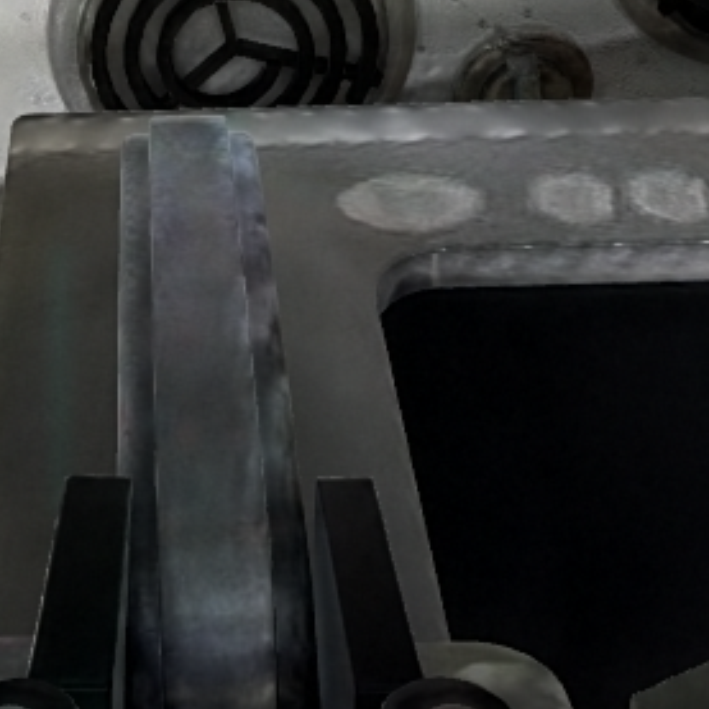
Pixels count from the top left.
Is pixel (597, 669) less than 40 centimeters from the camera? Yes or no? Yes
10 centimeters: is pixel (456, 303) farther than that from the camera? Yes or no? Yes
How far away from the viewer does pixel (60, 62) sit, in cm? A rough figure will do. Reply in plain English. Roughly 49 centimeters from the viewpoint.
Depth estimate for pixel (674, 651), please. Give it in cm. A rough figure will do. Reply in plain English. Looks like 19 centimeters.
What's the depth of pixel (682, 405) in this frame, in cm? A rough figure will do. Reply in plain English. About 22 centimeters from the camera.
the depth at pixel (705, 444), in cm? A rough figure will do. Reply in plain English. 21 centimeters.
